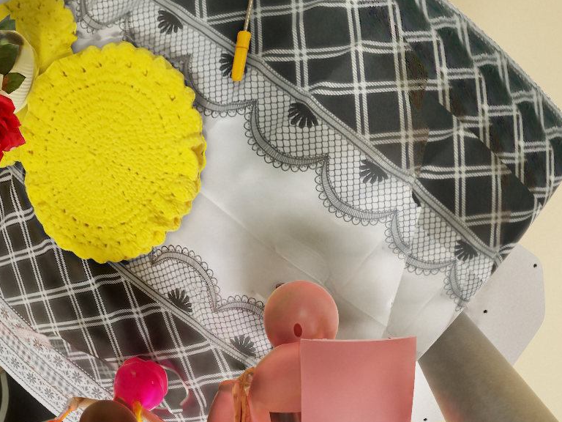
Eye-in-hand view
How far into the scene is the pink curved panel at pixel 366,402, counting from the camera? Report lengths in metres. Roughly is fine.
0.08 m
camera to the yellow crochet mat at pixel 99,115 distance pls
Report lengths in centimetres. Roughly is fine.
42 cm
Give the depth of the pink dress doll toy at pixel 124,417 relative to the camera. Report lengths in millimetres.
355 mm
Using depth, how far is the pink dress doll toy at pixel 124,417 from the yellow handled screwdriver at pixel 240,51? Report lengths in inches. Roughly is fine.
17 in
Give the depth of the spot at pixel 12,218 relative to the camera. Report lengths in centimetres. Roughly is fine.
47 cm
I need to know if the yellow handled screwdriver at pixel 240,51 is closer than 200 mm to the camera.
no
